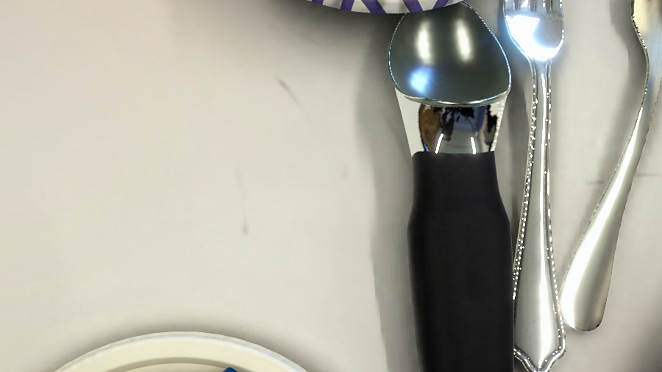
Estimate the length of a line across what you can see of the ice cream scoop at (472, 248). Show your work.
Real size ≈ 3.5 cm
Opposite edges: (407, 255), (511, 244)
Apparent size = √((511 − 407)² + (255 − 244)²) = 105 px
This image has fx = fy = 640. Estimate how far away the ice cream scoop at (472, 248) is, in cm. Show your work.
Distance = focal length × real size ÷ apparent size = 640 × 3.5 ÷ 105 = 21.3 cm
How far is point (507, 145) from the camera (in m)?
0.252
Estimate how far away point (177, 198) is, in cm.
24.5
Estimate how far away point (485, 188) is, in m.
0.220
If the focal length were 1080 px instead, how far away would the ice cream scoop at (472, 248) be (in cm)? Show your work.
Distance = focal length × real size ÷ apparent size = 1080 × 3.5 ÷ 105 = 36.0 cm
